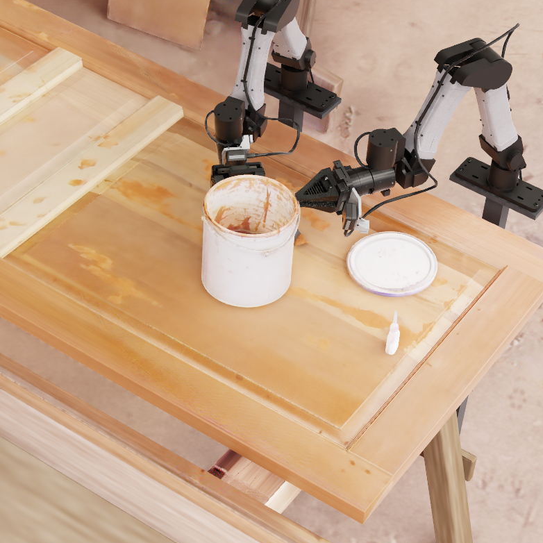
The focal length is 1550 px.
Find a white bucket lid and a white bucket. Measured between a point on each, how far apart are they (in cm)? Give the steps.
White bucket lid: at (416, 262), depth ≈ 313.7 cm
White bucket: at (237, 272), depth ≈ 295.2 cm
Offset across the image ≈ 34.7 cm
Depth offset = 313.7 − 295.2 = 18.5 cm
Straight-line distance = √(offset across the image² + depth offset²) = √(34.7² + 18.5²) = 39.3 cm
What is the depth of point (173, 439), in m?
3.79
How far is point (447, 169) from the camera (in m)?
4.68
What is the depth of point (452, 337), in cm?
299.4
